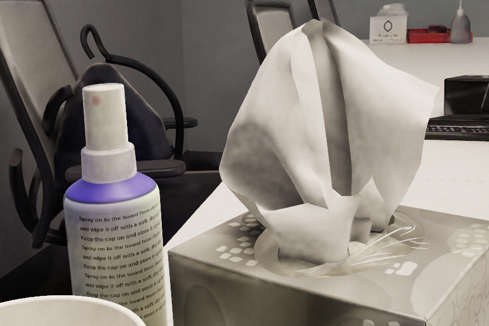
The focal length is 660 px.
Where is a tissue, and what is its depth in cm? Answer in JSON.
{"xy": [334, 108], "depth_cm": 31.8}
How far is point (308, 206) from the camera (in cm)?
26.3
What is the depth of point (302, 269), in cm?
26.2
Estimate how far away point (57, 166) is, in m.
1.581
